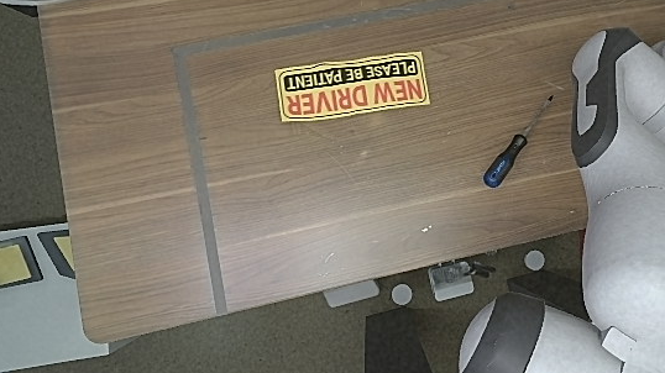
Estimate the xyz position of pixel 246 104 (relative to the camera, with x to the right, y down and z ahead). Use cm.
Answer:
(-13.6, -15.2, 94.2)

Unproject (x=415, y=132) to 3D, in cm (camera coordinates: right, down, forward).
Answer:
(16.3, -10.2, 91.6)

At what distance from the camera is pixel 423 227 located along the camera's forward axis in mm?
909

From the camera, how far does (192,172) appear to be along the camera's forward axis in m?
0.945

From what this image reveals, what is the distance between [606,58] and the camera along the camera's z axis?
53.4 cm

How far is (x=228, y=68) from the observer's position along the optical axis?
0.947 m

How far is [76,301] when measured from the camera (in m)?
1.526

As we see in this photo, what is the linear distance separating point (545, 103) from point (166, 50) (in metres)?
0.689

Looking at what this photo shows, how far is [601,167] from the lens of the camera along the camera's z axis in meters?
0.450

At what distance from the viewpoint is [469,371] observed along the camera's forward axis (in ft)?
1.308

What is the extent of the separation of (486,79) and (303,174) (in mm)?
378

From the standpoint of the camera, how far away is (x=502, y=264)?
173.8cm

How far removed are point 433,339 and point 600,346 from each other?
1439mm
